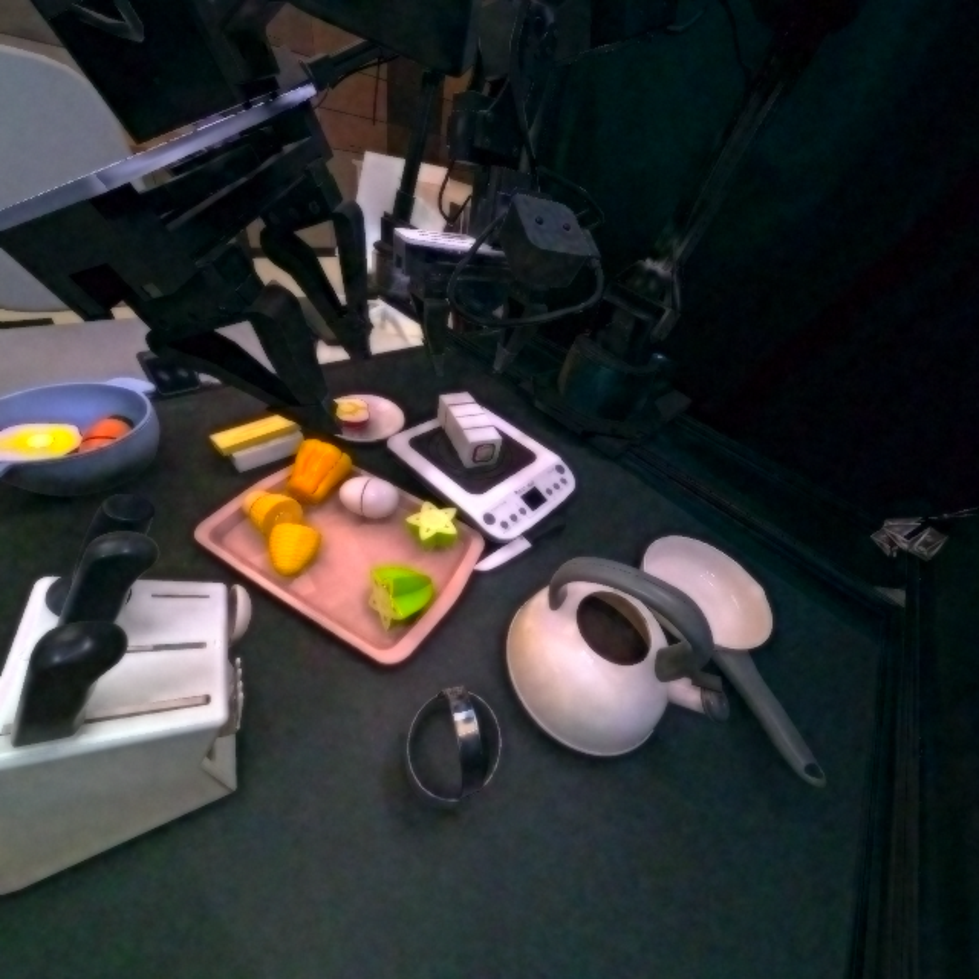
Please compute the straight-line distance between the white toy appliance seen at [519, 493] and the white kettle seen at [578, 666]. Approximately 7.5 inches.
Give me the width of the white kettle, please. 5.4 inches or so.
